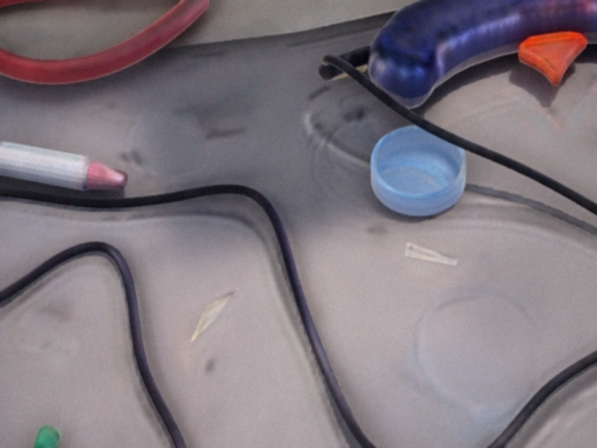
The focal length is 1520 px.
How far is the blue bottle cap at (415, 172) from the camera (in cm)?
51.7
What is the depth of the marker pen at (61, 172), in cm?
53.6
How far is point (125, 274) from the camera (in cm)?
50.1
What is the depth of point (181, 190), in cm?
52.1
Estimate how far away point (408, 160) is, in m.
0.528
